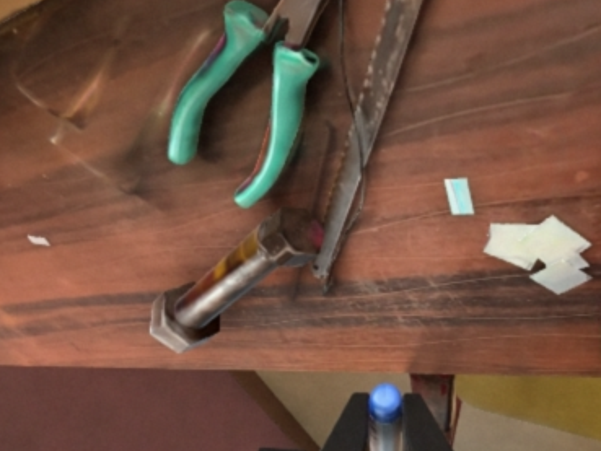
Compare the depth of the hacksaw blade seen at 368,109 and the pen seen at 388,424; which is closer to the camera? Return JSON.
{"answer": "pen"}
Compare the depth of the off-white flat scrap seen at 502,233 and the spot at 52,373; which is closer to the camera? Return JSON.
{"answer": "off-white flat scrap seen at 502,233"}
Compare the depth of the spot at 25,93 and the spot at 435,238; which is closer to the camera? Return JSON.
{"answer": "spot at 435,238"}
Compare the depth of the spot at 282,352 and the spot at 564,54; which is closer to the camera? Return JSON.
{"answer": "spot at 564,54"}
